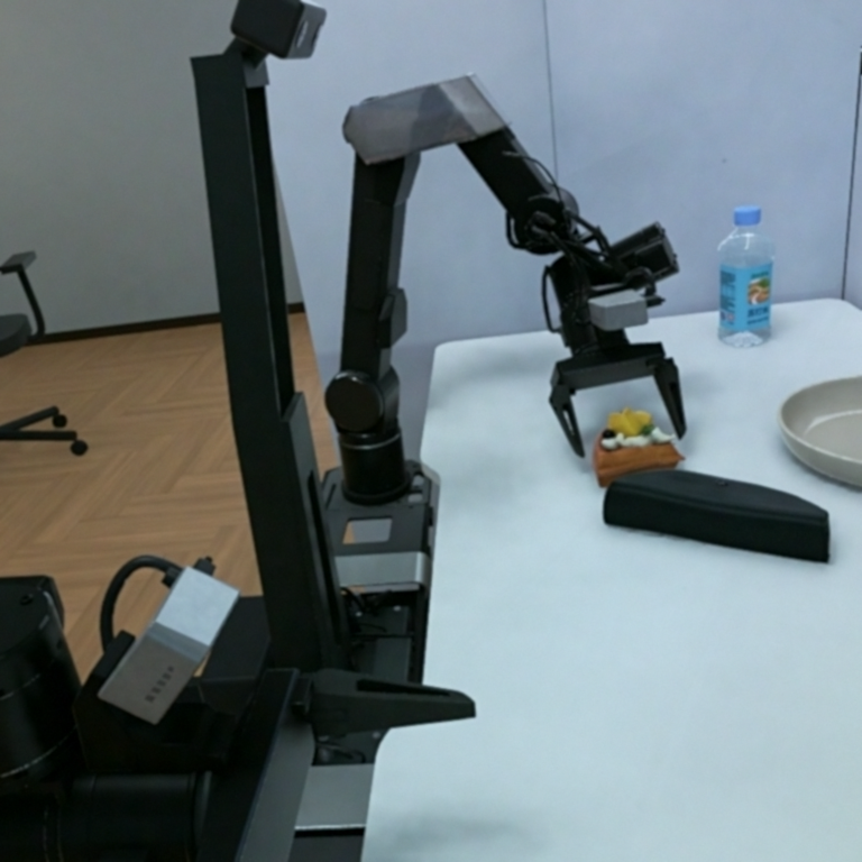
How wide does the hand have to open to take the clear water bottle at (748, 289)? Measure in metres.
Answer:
0.062 metres
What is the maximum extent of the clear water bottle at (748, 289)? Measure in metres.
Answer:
0.153 metres
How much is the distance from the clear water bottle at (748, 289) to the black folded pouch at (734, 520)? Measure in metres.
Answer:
0.472 metres
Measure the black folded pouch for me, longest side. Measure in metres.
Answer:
0.172 metres
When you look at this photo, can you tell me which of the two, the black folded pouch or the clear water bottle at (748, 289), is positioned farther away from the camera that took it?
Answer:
the clear water bottle
